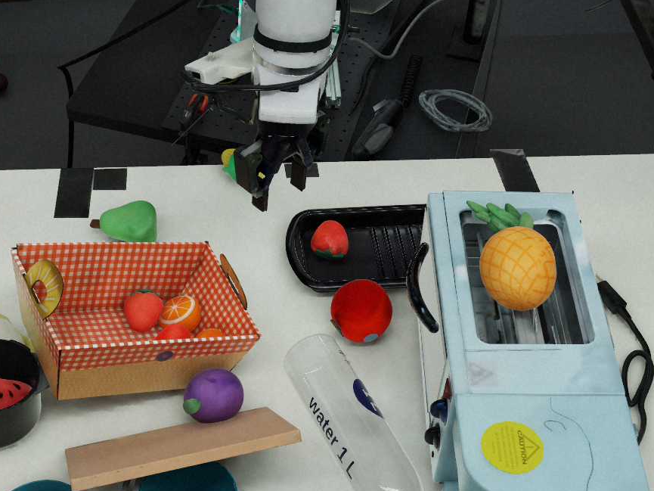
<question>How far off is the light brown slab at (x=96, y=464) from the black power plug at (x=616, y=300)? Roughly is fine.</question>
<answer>0.7 m</answer>
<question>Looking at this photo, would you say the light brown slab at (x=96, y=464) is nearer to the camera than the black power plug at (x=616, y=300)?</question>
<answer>Yes</answer>
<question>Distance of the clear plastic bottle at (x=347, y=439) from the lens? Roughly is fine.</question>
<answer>1.3 m</answer>
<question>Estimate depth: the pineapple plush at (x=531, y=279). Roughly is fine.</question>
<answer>1.3 m</answer>
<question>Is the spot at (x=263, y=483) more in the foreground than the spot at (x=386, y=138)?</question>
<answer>Yes</answer>
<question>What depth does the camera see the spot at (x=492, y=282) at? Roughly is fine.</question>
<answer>1.3 m</answer>
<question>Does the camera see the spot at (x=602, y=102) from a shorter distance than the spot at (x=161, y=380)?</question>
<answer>No</answer>
